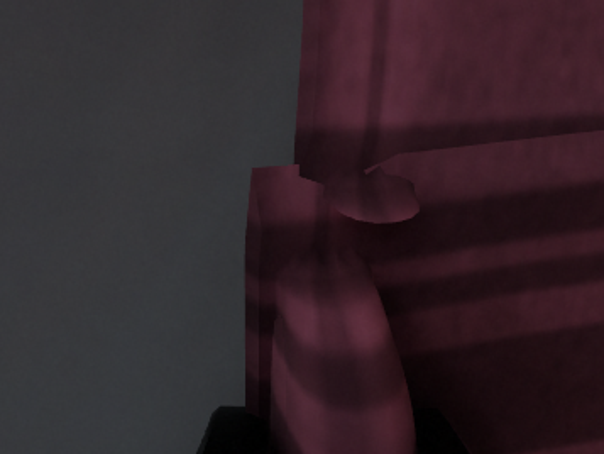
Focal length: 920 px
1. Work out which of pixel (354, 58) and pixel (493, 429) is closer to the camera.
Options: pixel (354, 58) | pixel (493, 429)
pixel (354, 58)
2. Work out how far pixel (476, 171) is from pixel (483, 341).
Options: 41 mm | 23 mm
23 mm
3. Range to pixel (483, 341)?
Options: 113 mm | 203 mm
113 mm
